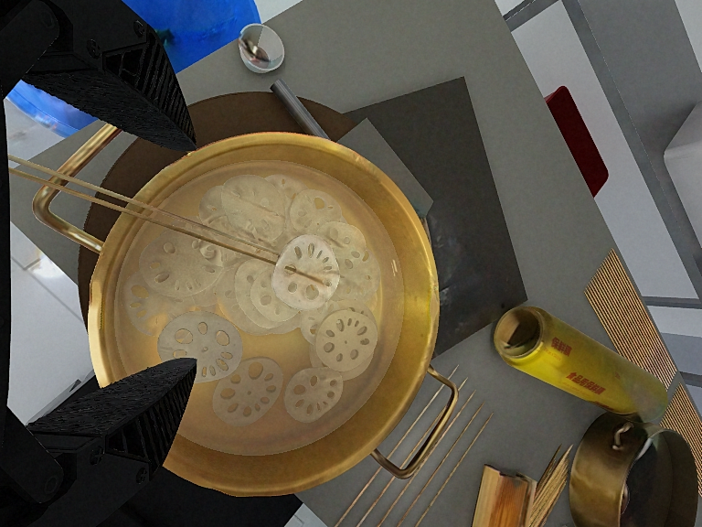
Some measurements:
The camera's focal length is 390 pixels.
the yellow cling film roll seen at (571, 359) real width = 4.1 inches
the small white bowl seen at (260, 44)_width = 2.2 inches
